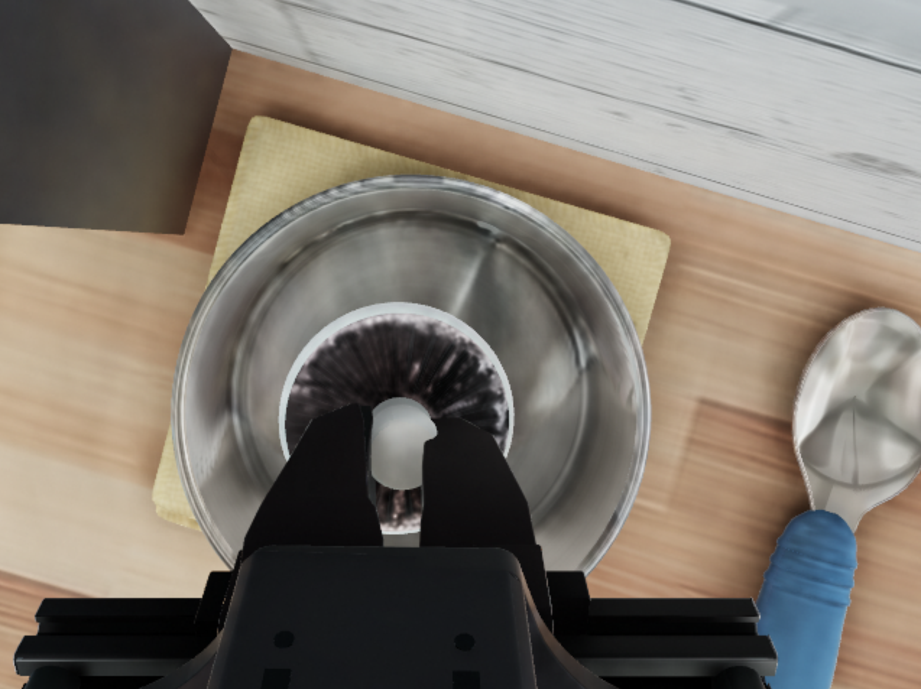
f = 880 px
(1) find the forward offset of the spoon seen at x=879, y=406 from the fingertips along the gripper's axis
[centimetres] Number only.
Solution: 5.4
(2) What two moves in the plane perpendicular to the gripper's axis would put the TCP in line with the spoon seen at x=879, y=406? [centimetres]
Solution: right: 11.6, then down: 2.1
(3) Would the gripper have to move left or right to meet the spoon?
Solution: right
